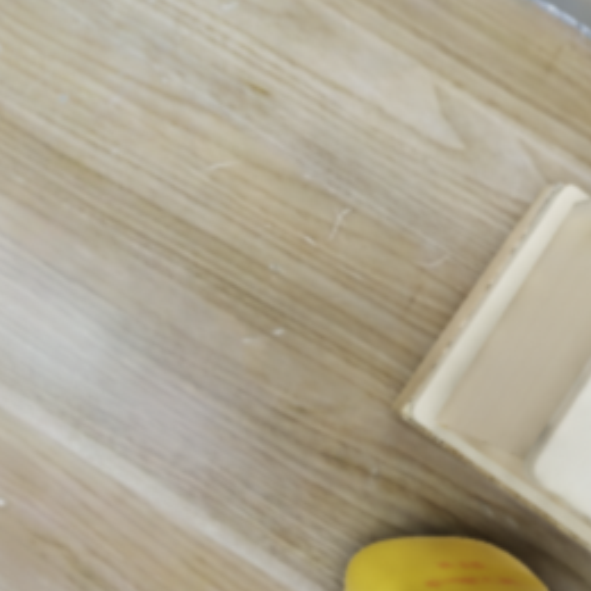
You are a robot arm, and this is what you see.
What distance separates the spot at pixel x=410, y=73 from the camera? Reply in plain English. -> The spot at pixel x=410, y=73 sits 35.0 cm from the camera.
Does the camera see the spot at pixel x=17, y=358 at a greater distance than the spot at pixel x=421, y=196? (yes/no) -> No
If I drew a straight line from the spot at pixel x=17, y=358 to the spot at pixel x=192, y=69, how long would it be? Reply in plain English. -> The distance from the spot at pixel x=17, y=358 to the spot at pixel x=192, y=69 is 18.6 cm.
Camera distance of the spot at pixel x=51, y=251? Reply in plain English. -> From where the picture was taken, the spot at pixel x=51, y=251 is about 30.7 cm away.
